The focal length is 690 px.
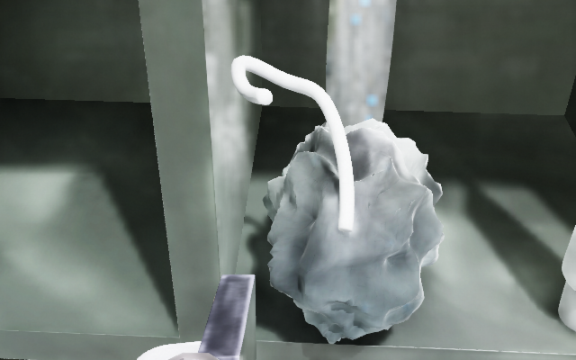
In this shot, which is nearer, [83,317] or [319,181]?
[319,181]

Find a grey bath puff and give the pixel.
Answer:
(351, 185)

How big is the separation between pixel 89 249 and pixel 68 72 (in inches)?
6.03

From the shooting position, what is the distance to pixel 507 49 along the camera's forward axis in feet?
1.373

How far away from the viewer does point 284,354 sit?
296 millimetres

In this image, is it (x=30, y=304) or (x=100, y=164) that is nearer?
(x=30, y=304)

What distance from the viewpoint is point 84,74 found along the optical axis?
1.453 ft

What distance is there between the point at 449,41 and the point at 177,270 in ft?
0.773

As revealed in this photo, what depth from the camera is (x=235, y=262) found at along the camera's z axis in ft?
1.061

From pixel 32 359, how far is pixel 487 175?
0.253 metres

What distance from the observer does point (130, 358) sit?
0.993 feet

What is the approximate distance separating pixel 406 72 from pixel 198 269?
22.0cm

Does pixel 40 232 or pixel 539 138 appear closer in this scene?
pixel 40 232

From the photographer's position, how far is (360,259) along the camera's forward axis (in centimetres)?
24.6

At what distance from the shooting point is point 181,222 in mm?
255

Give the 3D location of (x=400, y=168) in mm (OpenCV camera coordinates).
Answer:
(43, -4, 269)

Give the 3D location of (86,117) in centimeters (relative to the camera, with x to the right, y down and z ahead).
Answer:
(-12.7, -3.9, 43.7)

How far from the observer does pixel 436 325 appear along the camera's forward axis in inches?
11.80
